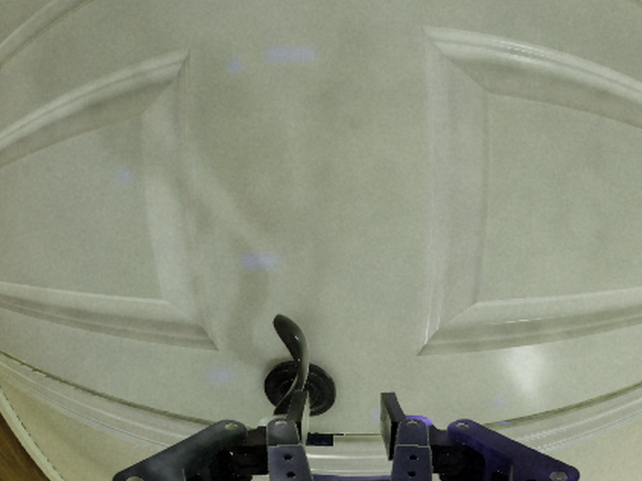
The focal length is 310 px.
Input: Give me the depth of the surface at [394, 26]. I need it in mm.
Output: 173 mm
Input: Tell me which way, left or right, the TCP should go for the surface at [394, 26].
Output: right
Input: how do i move the hand so it points straight at the surface at [521, 318], left/right and up/down
I need it in mm.
Output: right by 162 mm and up by 28 mm
Input: Describe the move, relative to the hand, that would put the fingertips at the surface at [444, 321]. I need it in mm.
Output: right by 86 mm, up by 30 mm and forward by 89 mm
Input: Please report the up or down distance, in the wrist camera image, between the gripper's pointing line and the surface at [394, 26]. I need it in mm.
Output: up by 241 mm
